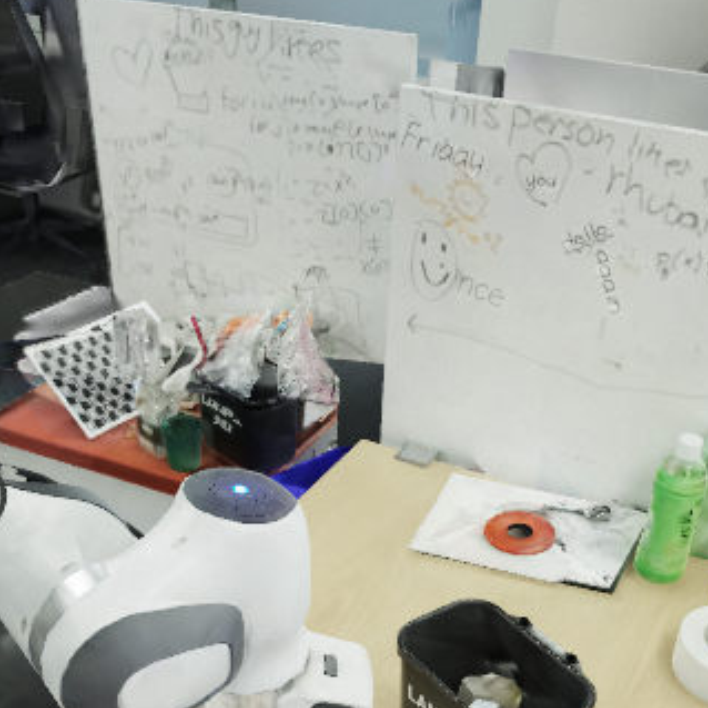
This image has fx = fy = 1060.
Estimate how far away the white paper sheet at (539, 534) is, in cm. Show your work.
Real size ≈ 28.5 cm
Opposite edges: (430, 511), (632, 554)
Size in pixels = sqrt((632 - 430)^2 + (554 - 511)^2) = 207 px
Depth = focal length * real size / size in pixels = 1060 * 28.5 / 207 = 145.9 cm
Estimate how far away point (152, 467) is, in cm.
190.4
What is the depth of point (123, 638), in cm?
58.0
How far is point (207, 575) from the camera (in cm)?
60.8
